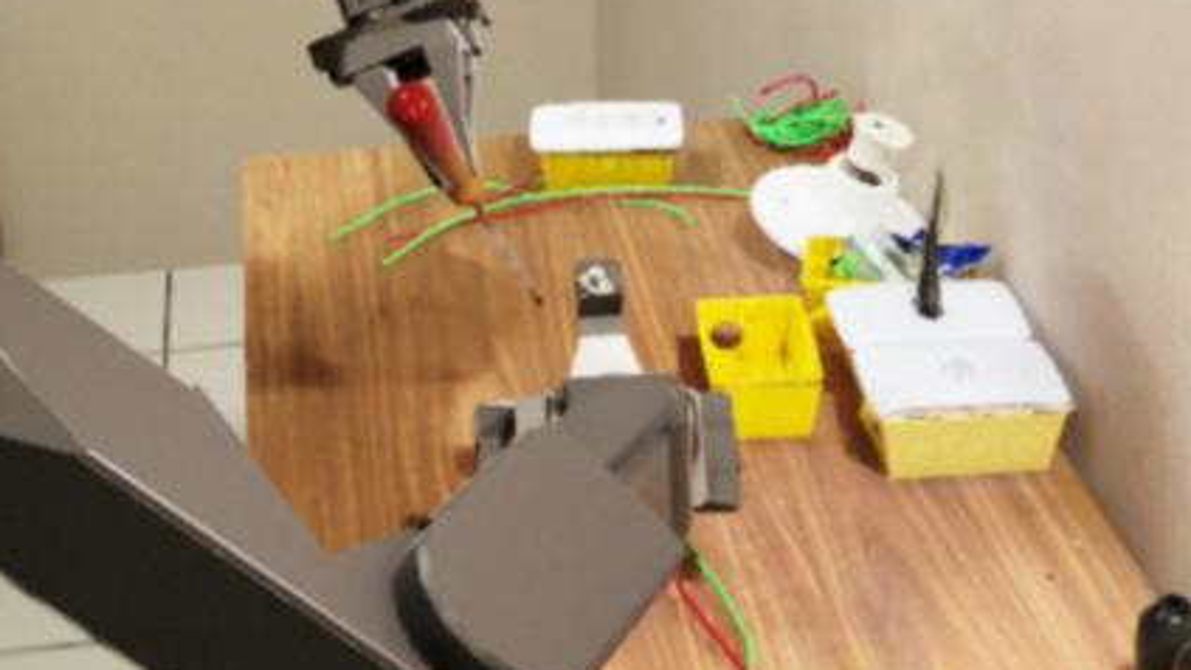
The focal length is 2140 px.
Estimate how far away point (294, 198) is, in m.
1.741
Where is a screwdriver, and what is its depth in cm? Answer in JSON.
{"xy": [432, 133], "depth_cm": 118.2}
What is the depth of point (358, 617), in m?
0.760
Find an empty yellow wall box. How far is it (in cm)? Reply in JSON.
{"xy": [775, 361], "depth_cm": 145.4}
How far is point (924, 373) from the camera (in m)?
1.324
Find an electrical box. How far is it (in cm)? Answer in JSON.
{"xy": [995, 412], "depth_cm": 129.2}
